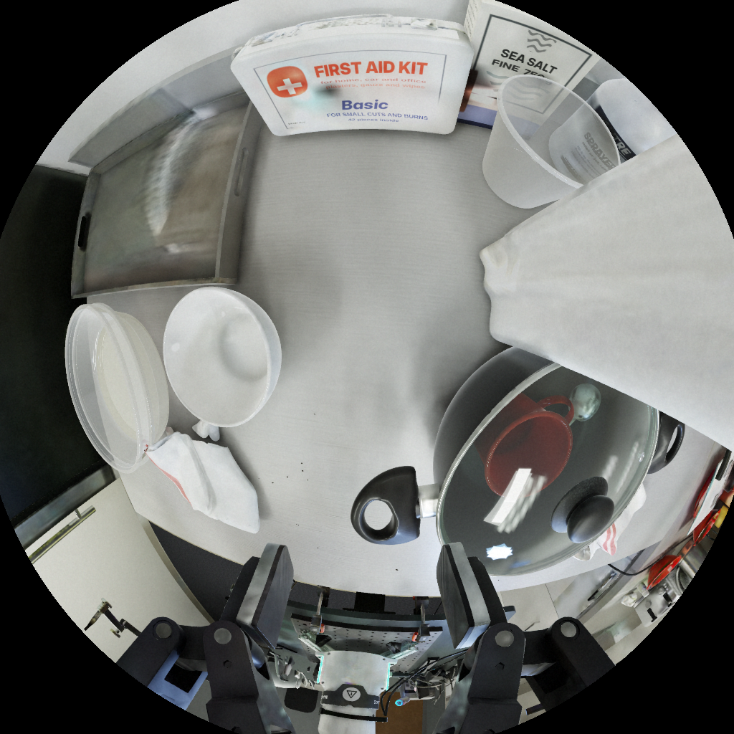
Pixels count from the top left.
Could you estimate how far the grey tray at column 163, row 228 is from the camera, in centimeters? Just the number.
Answer:
25.6
Distance of the translucent plastic container at column 535, row 115 from the lens, in centimeters? Just the number.
Answer:
13.7
The white bowl at column 220, row 348 — depth, in centimeters? Just the number.
Answer:
28.1
